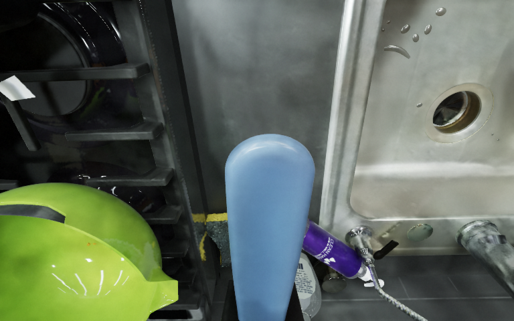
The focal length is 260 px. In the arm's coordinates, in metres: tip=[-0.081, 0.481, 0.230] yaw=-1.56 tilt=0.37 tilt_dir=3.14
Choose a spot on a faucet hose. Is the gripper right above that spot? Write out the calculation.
Faucet hose: pixel (372, 272)
Where the gripper would land: (259, 96)
Offset right in the picture ≈ 0.175 m
Offset up in the picture ≈ -0.249 m
Picture right, in the arm's axes = (cos(yaw), sin(yaw)) = (cos(-1.56), sin(-1.56)) = (0.011, -1.000)
Picture up, in the arm's axes = (-sin(yaw), cos(yaw)) = (1.000, 0.011)
Move = offset right × picture right + offset up × picture up = 0.175 × (0.011, -1.000) + (-0.249) × (1.000, 0.011) = (-0.247, -0.178) m
New position = tip + move = (-0.081, 0.481) + (-0.247, -0.178) = (-0.328, 0.303) m
Length of the move = √((-0.247)² + (-0.178)²) = 0.304 m
Lined up (within 0.02 m)? 0.304 ≥ 0.02, so no
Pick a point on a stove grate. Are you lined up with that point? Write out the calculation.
Stove grate: pixel (127, 24)
Where the gripper would land: (259, 96)
Offset right in the picture ≈ -0.116 m
Offset up in the picture ≈ 0.088 m
Picture right, in the arm's axes = (cos(yaw), sin(yaw)) = (cos(-1.56), sin(-1.56)) = (0.011, -1.000)
Picture up, in the arm's axes = (-sin(yaw), cos(yaw)) = (1.000, 0.011)
Move = offset right × picture right + offset up × picture up = -0.116 × (0.011, -1.000) + 0.088 × (1.000, 0.011) = (0.087, 0.117) m
New position = tip + move = (-0.081, 0.481) + (0.087, 0.117) = (0.006, 0.598) m
Length of the move = √(0.087² + 0.117²) = 0.146 m
Lined up (within 0.02 m)? 0.146 ≥ 0.02, so no
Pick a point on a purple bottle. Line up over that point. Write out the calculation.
Purple bottle: pixel (338, 253)
Where the gripper would land: (259, 96)
Offset right in the picture ≈ 0.131 m
Offset up in the picture ≈ -0.243 m
Picture right, in the arm's axes = (cos(yaw), sin(yaw)) = (cos(-1.56), sin(-1.56)) = (0.011, -1.000)
Picture up, in the arm's axes = (-sin(yaw), cos(yaw)) = (1.000, 0.011)
Move = offset right × picture right + offset up × picture up = 0.131 × (0.011, -1.000) + (-0.243) × (1.000, 0.011) = (-0.242, -0.134) m
New position = tip + move = (-0.081, 0.481) + (-0.242, -0.134) = (-0.323, 0.347) m
Length of the move = √((-0.242)² + (-0.134)²) = 0.277 m
Already lined up (within 0.02 m)? 0.277 ≥ 0.02, so no
